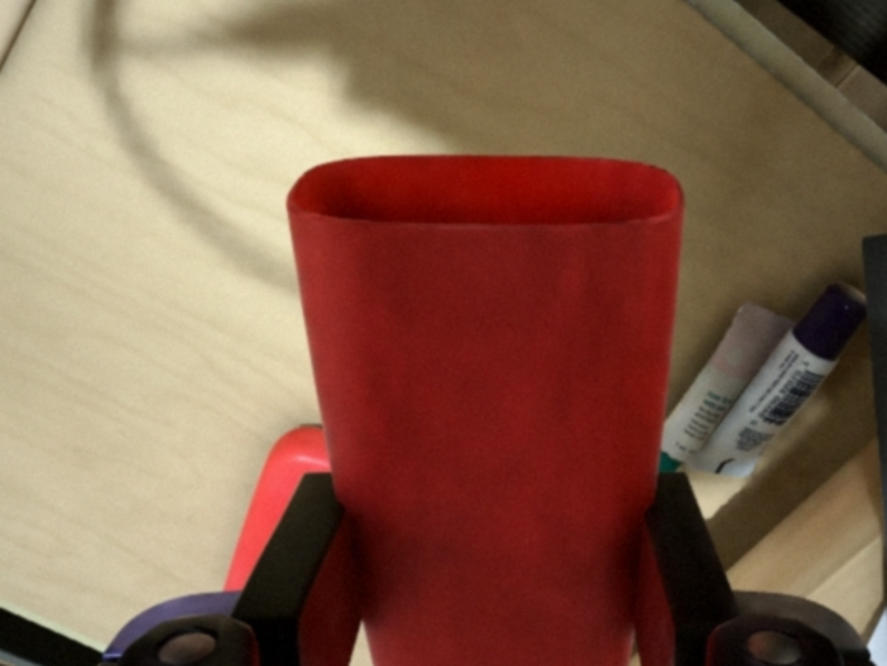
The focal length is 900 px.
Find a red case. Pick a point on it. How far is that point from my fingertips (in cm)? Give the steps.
Where the fingertips would meet: at (498, 531), depth ≈ 12.6 cm
Red case: at (540, 365), depth ≈ 9.6 cm
Ahead = object depth − fingertip depth = 9.6 − 12.6 = -3.0 cm
Right of the fingertips ≈ 0.5 cm
Down from the fingertips ≈ -2.6 cm
Straight-line distance = √(ahead² + right² + down²) = √((-3.0)² + 0.5² + (-2.6)²) = 4.0 cm
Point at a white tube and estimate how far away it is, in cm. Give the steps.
Position in the image: (748, 424)
Opposite edges: (740, 396), (782, 429)
Size in the image = √((782 − 740)² + (429 − 396)²) = 53 px
Actual size ≈ 1.9 cm
Distance = focal length × actual size / size in the image = 900 × 1.9 / 53 = 32.3 cm
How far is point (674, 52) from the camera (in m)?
0.257
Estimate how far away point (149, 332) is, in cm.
29.8
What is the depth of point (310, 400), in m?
0.312
